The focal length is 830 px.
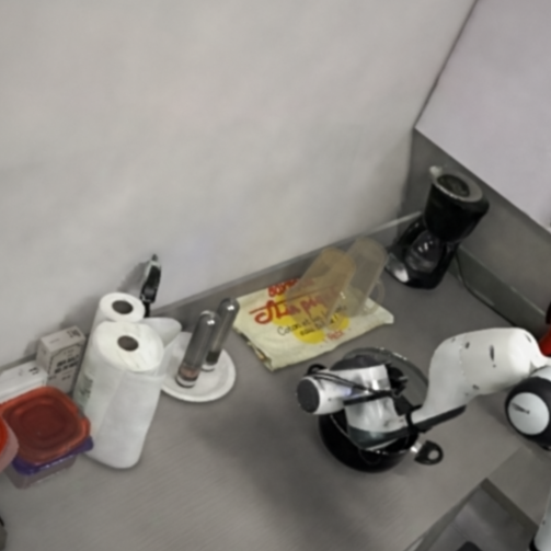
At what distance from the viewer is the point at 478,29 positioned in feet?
6.910

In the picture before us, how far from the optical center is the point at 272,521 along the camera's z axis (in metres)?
1.733

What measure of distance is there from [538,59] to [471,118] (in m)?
0.235

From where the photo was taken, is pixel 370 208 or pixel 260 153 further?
pixel 370 208

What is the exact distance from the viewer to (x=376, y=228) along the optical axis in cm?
259.7

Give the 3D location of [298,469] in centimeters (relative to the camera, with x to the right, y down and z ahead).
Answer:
(5.2, 44.3, 186.8)

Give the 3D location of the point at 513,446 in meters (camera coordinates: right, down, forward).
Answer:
(0.639, 0.459, 2.179)

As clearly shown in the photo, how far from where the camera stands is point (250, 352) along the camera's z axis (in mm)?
2115

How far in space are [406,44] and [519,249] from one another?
867mm

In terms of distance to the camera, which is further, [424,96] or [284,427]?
[424,96]

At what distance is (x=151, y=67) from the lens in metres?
1.433

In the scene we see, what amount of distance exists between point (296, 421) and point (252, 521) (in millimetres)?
328

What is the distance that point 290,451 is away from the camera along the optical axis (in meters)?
1.901

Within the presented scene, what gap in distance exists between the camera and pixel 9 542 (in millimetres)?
1508

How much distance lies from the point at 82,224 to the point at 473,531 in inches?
52.42

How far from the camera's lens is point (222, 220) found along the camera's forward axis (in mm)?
1923

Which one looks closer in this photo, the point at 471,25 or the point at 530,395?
the point at 530,395
